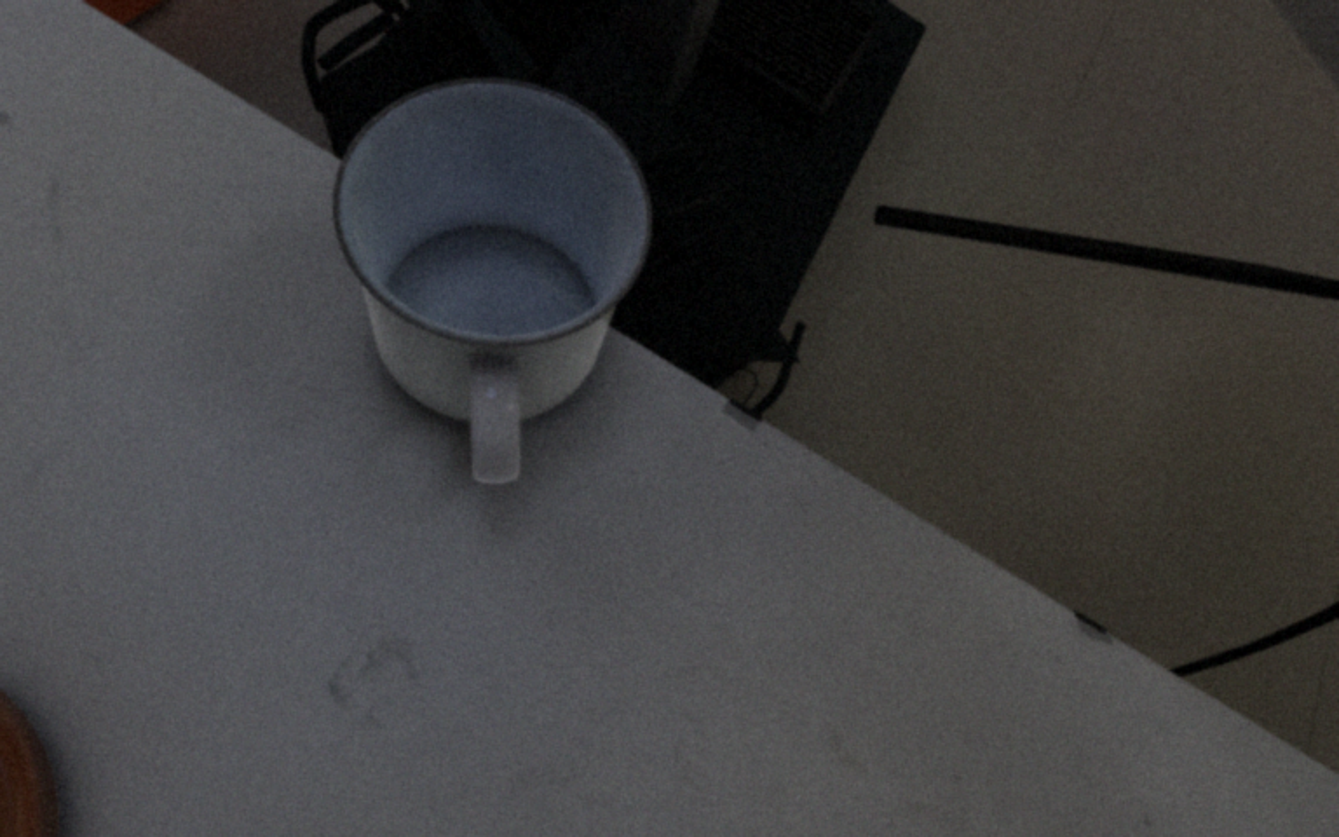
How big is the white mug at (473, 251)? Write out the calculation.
True span ~ 12.9 cm
Edges: (390, 372), (576, 102)
Apparent span = sqrt((576 - 390)**2 + (372 - 102)**2) = 328 px
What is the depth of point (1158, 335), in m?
1.173
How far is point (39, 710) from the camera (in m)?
0.293
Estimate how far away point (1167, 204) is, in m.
1.260
